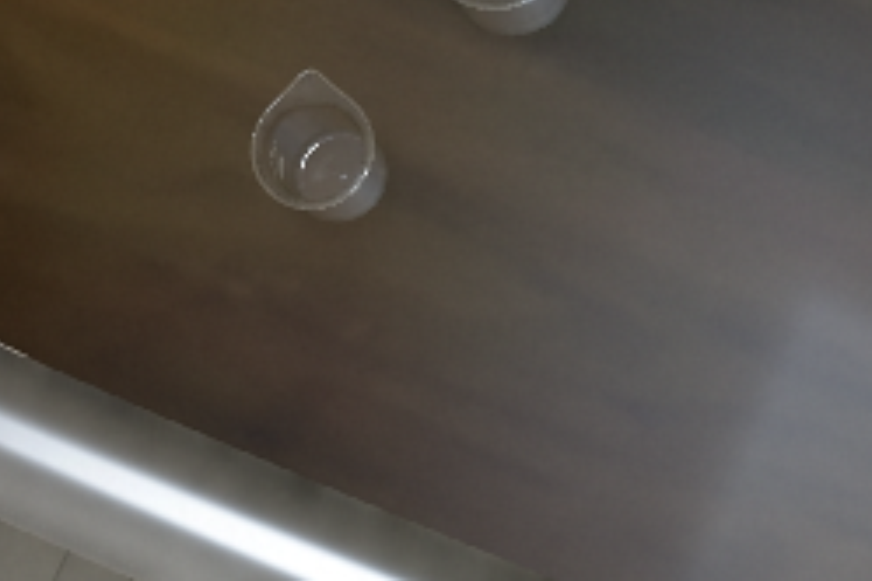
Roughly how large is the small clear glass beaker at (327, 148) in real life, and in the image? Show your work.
Actual span ≈ 4.8 cm
Edge pixels: (279, 202), (361, 112)
Apparent span = √((361 − 279)² + (202 − 112)²) = 122 px
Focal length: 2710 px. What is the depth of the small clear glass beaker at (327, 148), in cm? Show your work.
Depth = focal length × actual span / apparent span = 2710 × 4.8 / 122 = 106.6 cm
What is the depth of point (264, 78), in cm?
115.9
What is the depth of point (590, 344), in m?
1.130
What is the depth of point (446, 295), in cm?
113.7
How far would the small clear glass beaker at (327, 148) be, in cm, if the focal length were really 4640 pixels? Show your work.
Depth = focal length × actual span / apparent span = 4640 × 4.8 / 122 = 182.6 cm
